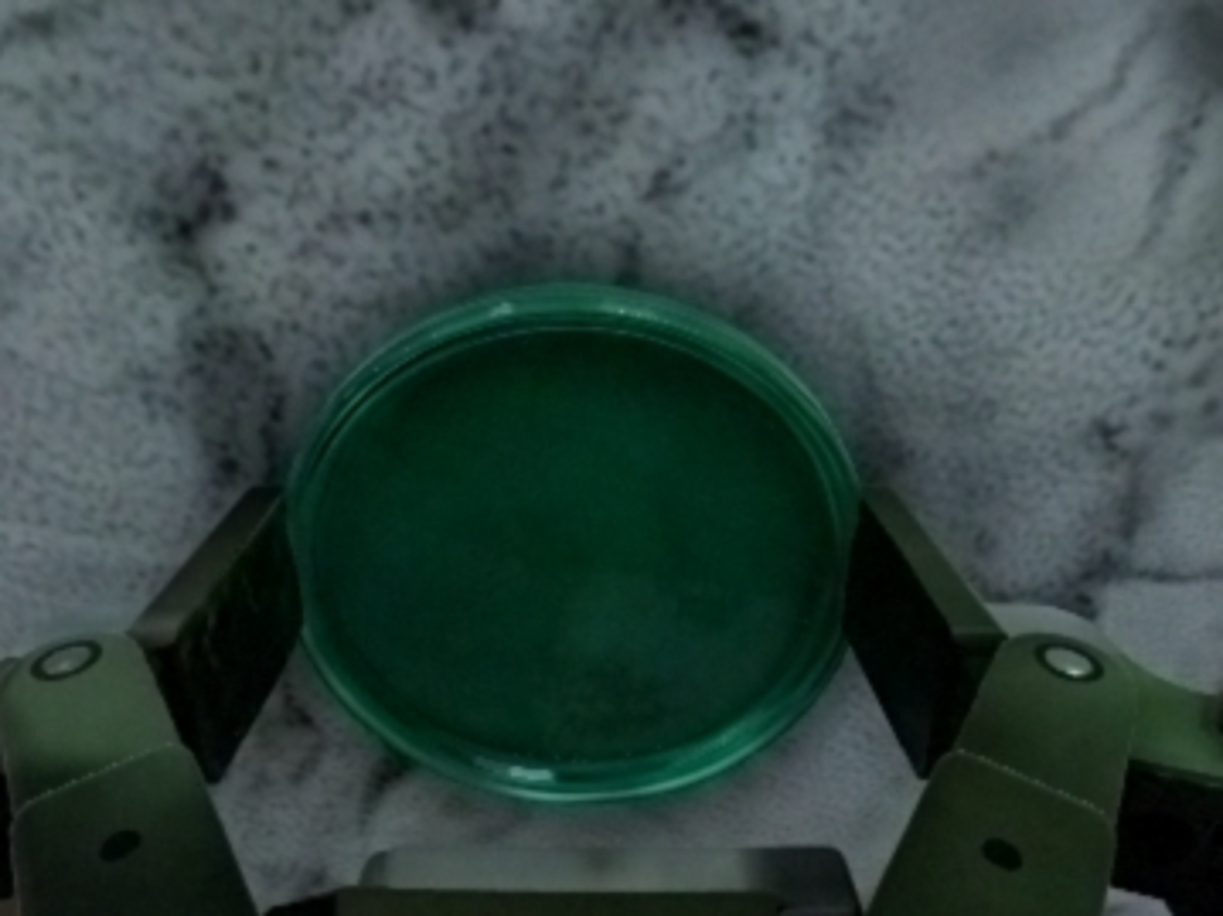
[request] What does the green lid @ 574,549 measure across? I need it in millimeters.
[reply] I'd put it at 81 mm.
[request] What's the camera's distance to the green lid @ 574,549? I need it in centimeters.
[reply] I'd estimate 12.1 cm.
